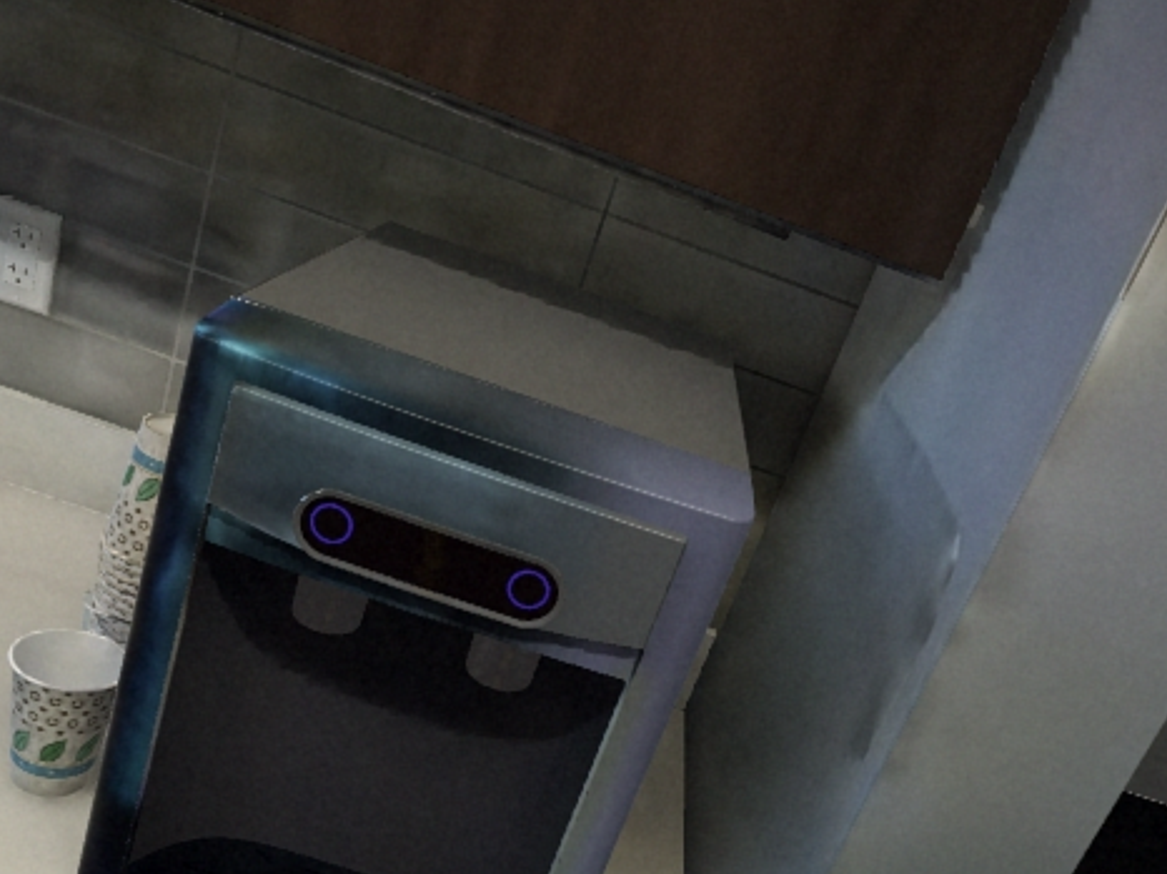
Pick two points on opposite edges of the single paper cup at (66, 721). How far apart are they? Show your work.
Actual span ~ 13.4 cm
Edges: (66, 629), (66, 795)
Span in pixels = 795 - 629 = 166 px
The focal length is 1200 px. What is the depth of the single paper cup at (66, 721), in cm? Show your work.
Depth = focal length * actual span / span in pixels = 1200 * 13.4 / 166 = 96.9 cm
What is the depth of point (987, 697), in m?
0.733
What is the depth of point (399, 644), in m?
0.875
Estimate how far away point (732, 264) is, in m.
1.280
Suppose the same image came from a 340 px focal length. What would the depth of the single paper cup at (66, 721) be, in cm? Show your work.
Depth = focal length * actual span / span in pixels = 340 * 13.4 / 166 = 27.4 cm
